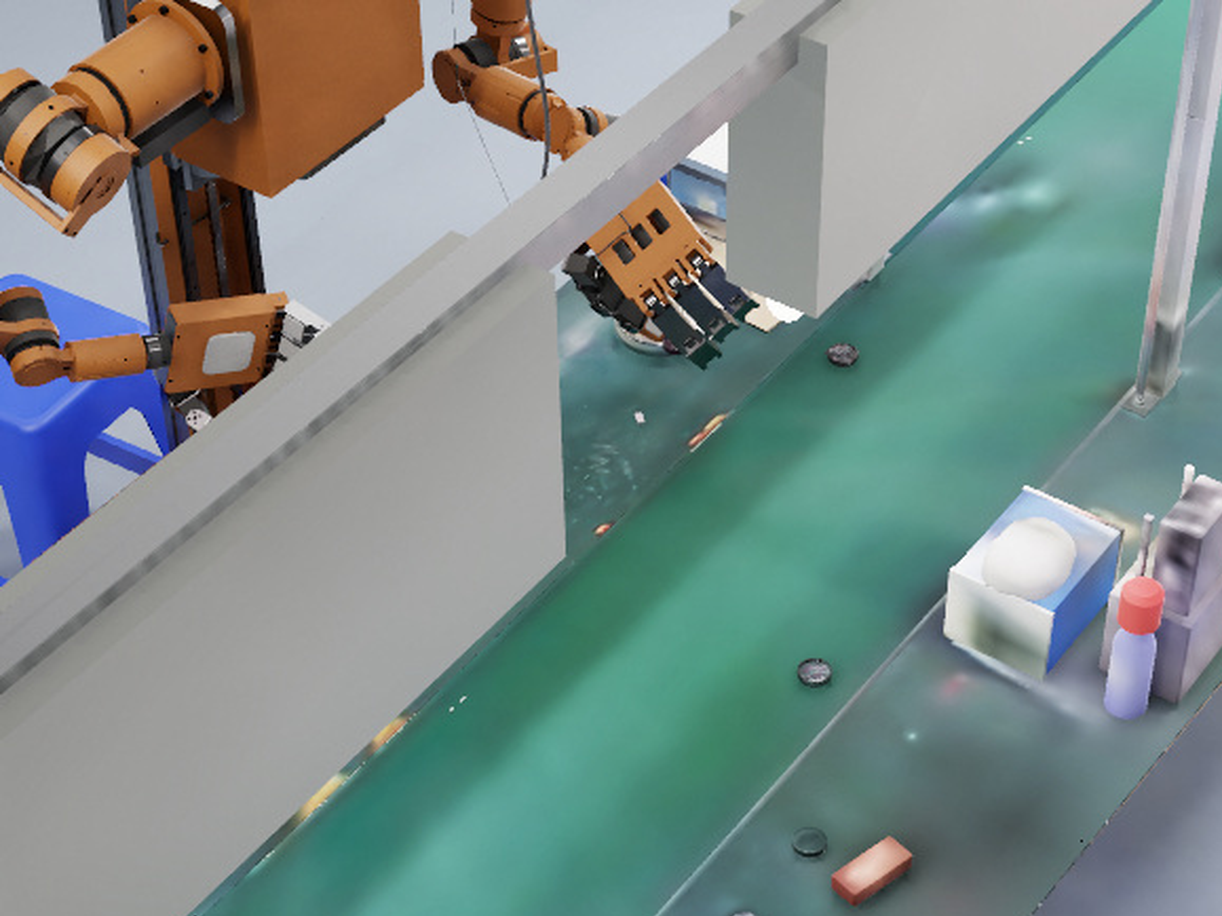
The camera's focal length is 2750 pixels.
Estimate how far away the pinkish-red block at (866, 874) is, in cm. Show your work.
Real size ≈ 8.7 cm
Opposite edges: (838, 894), (904, 848)
Size in the image = √((904 − 838)² + (894 − 848)²) = 80 px
Depth = focal length × real size / size in the image = 2750 × 8.7 / 80 = 299.1 cm
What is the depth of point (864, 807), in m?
2.96
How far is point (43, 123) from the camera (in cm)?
297.7
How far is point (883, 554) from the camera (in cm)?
325.7
